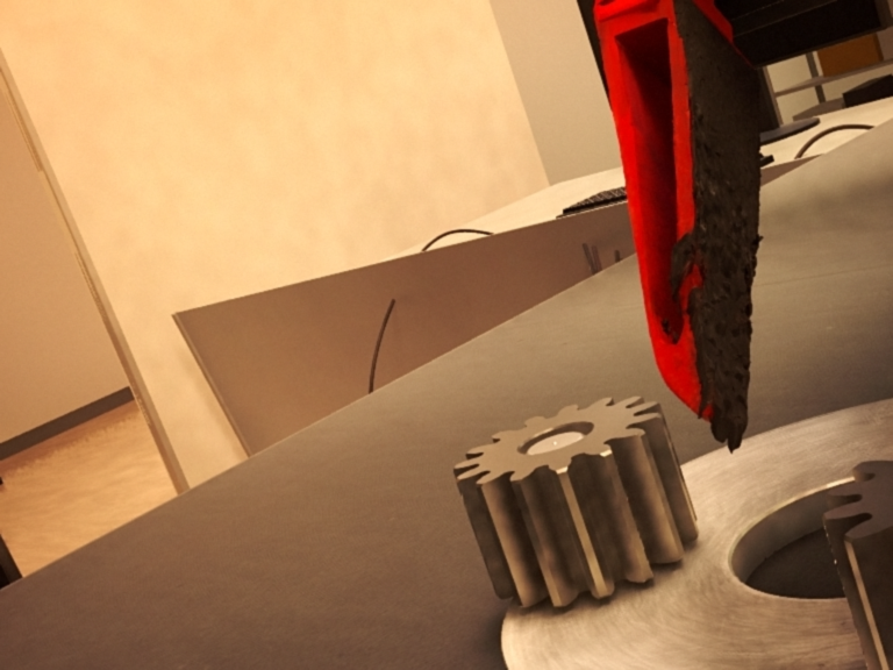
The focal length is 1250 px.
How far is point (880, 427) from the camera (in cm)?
26.4
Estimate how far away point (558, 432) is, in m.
0.249
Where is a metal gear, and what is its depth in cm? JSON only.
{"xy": [523, 525], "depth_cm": 23.3}
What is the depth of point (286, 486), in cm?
42.3
